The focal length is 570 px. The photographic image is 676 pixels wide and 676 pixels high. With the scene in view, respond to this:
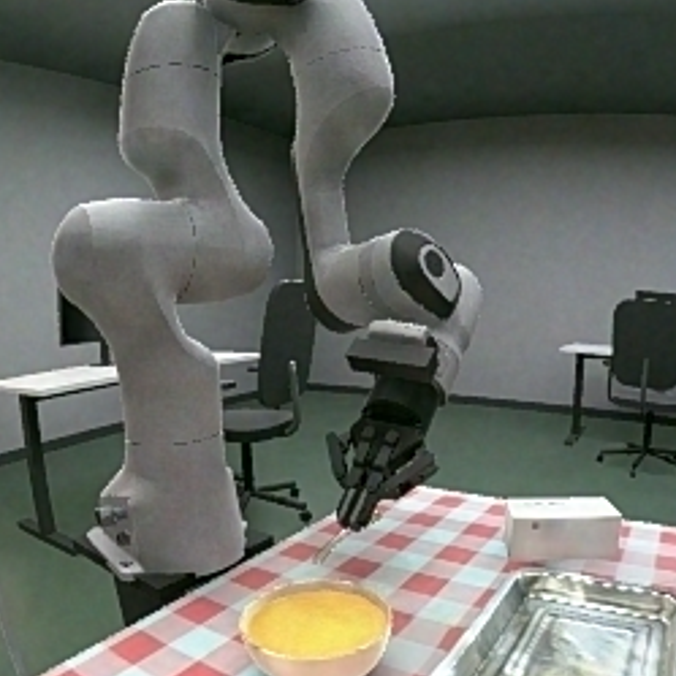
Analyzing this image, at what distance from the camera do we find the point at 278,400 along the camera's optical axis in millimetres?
2510

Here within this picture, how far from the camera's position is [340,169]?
0.681 m

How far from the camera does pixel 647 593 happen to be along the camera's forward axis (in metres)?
0.426

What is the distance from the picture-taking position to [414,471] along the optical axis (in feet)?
1.768

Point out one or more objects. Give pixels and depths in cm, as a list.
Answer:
- white box [585, 530]: 55.5 cm
- bowl [321, 644]: 36.2 cm

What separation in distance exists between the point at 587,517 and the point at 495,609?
0.636 feet

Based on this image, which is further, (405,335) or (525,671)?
(405,335)

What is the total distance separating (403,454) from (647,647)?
30.2 centimetres

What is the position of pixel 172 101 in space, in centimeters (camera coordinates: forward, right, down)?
(53.9, -17.5, -24.5)

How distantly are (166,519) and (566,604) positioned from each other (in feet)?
1.349

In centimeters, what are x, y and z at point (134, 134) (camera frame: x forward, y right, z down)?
(54.3, -21.3, -21.5)

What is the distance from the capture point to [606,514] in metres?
0.557

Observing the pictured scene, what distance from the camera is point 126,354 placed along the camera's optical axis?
54.1cm

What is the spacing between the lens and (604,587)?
44.9cm

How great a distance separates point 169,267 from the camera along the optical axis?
0.536 m

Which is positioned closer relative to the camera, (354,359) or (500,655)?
(500,655)

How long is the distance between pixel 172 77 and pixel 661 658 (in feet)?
2.335

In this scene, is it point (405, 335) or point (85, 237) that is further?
point (405, 335)
